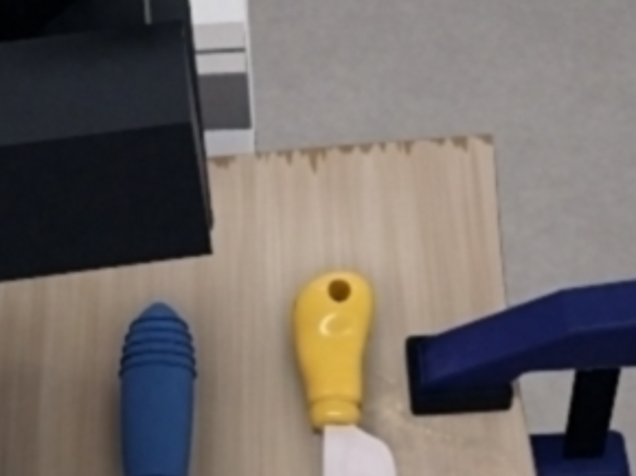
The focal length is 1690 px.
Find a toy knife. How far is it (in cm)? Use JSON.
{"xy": [330, 349], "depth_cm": 53.7}
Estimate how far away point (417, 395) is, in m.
0.53
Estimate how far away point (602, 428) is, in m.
0.56
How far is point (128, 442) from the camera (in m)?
0.51
